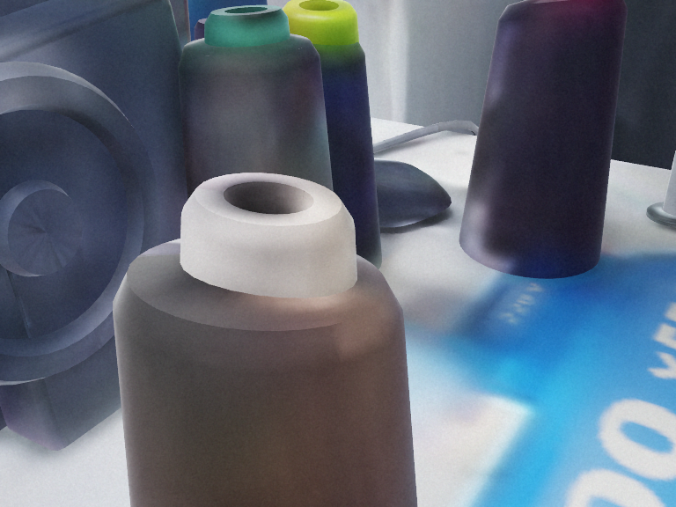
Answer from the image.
Input: Tell me the distance from the viewpoint to point column 401, row 444. Answer in inches.
Output: 4.6
Input: How far is the cord seen at column 398, row 138 from me, looking through this camera in inches?
Output: 19.3
Input: How far away does point column 71, row 153 sit from the point where this was shot in inches?
Output: 8.5
Input: How far does the camera sit from the dark thread cone seen at column 554, row 169 in inches?
Output: 12.3
